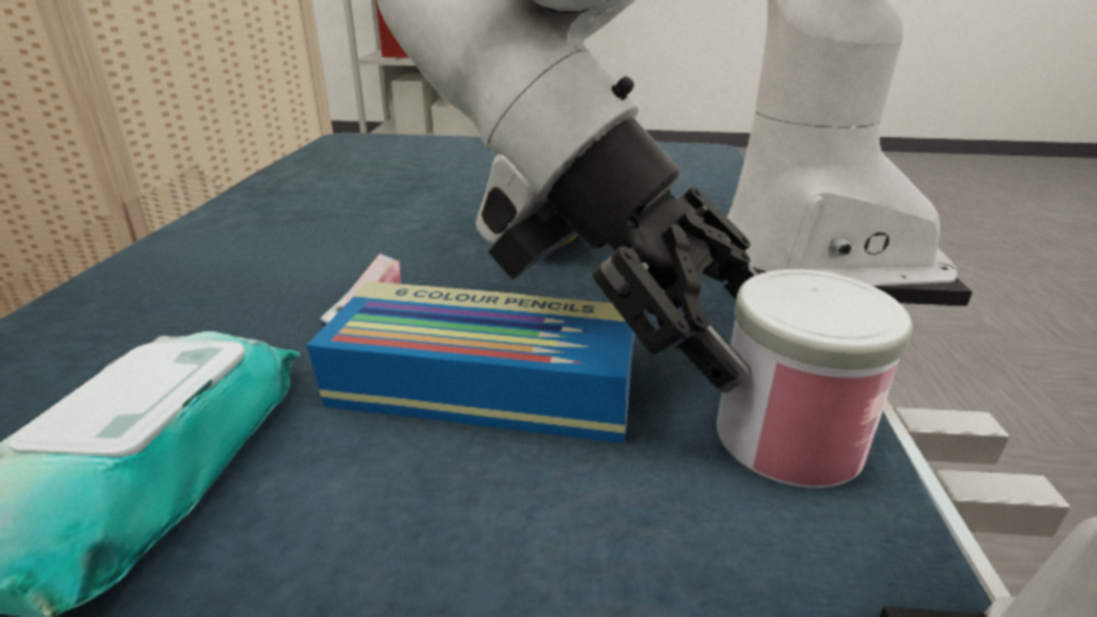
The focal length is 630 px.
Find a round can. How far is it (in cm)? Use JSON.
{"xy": [816, 420], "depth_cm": 34.7}
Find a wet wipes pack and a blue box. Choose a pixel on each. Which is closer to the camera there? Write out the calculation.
Wet wipes pack: at (107, 459), depth ≈ 30.8 cm
Blue box: at (482, 362), depth ≈ 39.5 cm
Depths: 30.8 < 39.5
Closer to the camera: wet wipes pack
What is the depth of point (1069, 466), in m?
1.460
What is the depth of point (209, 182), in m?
1.290
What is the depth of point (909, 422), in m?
0.483
